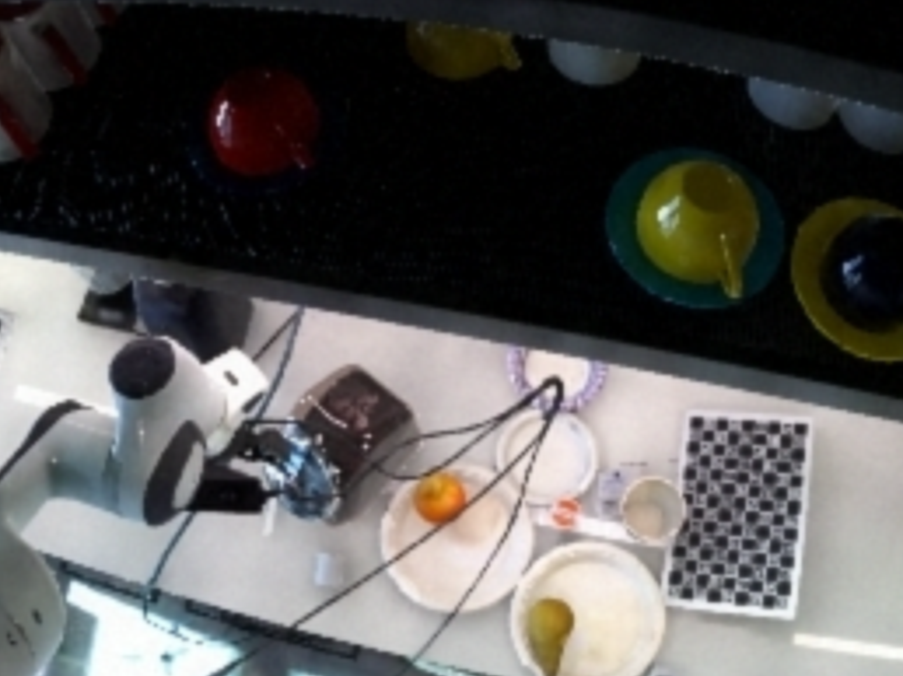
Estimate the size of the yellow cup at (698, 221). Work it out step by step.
Actual size ≈ 9.2 cm
Edges: (640, 200), (755, 241)
Size in the image = √((755 - 640)² + (241 - 200)²) = 122 px
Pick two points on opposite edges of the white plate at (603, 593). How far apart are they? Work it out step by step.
Actual size ≈ 22.0 cm
Edges: (532, 564), (640, 672)
Size in the image = √((640 - 532)² + (672 - 564)²) = 153 px
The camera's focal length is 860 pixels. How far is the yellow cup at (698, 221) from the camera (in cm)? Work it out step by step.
Distance = focal length × actual size / size in the image = 860 × 9.2 / 122 = 64.9 cm
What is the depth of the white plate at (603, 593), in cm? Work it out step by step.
Distance = focal length × actual size / size in the image = 860 × 22.0 / 153 = 123.7 cm
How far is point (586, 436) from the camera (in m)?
1.281
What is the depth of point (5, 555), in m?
0.590
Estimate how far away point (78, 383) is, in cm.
135.8
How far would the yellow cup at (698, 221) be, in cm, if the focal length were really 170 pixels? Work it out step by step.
Distance = focal length × actual size / size in the image = 170 × 9.2 / 122 = 12.8 cm
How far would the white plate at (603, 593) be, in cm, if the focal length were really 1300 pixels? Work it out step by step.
Distance = focal length × actual size / size in the image = 1300 × 22.0 / 153 = 186.9 cm
